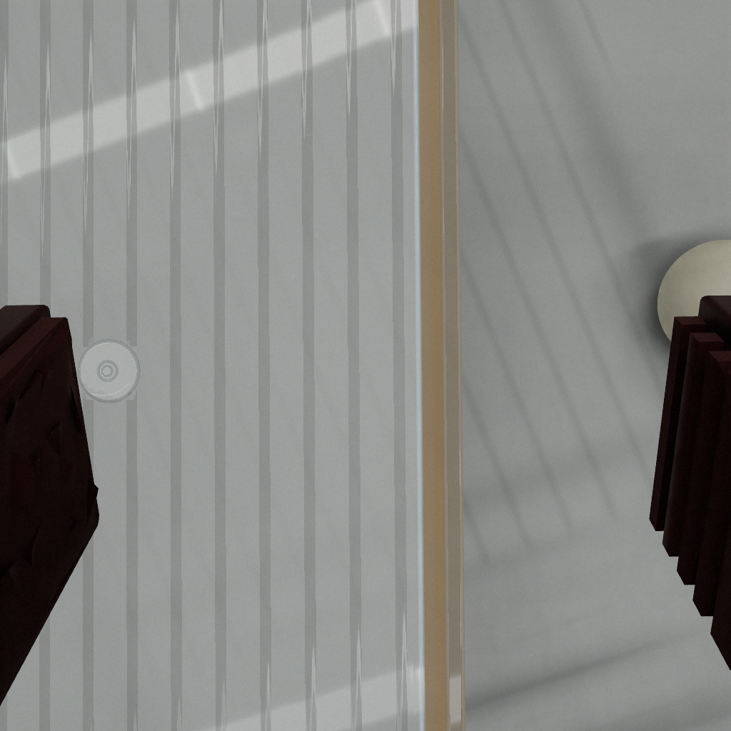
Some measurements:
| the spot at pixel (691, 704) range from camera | 0.190 m |
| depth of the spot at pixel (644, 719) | 0.191 m |
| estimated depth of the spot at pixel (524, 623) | 0.193 m |
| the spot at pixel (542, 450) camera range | 0.194 m |
